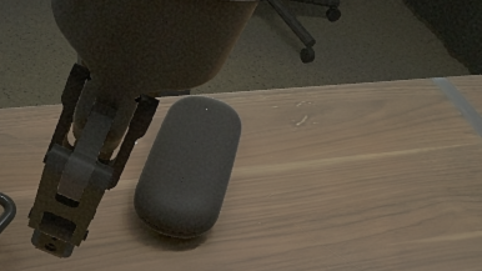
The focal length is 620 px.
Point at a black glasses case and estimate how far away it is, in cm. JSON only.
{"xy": [195, 171], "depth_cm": 49.1}
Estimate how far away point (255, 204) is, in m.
0.53
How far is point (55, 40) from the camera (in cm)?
220.4
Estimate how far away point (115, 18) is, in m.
0.21
